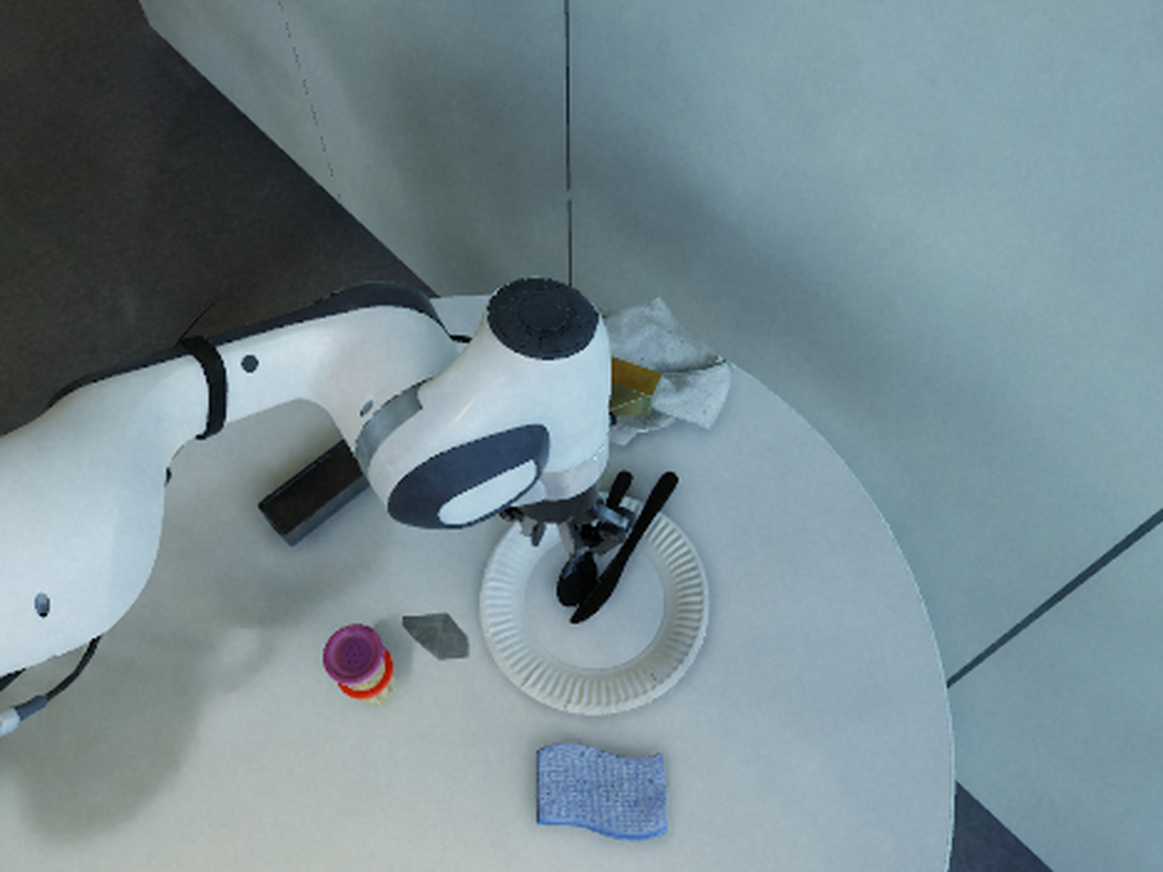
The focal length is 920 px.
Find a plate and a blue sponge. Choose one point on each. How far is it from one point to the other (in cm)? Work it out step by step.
Plate: at (659, 594), depth ≈ 92.9 cm
Blue sponge: at (590, 803), depth ≈ 80.5 cm
Offset across the image ≈ 16.6 cm
Depth offset = 92.9 - 80.5 = 12.4 cm
Total distance = √(offset across the image² + depth offset²) = √(16.6² + 12.4²) = 20.7 cm
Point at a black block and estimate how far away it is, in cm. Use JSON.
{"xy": [314, 500], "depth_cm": 95.2}
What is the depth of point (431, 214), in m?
2.195
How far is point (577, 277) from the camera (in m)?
1.799
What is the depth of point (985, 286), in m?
1.037
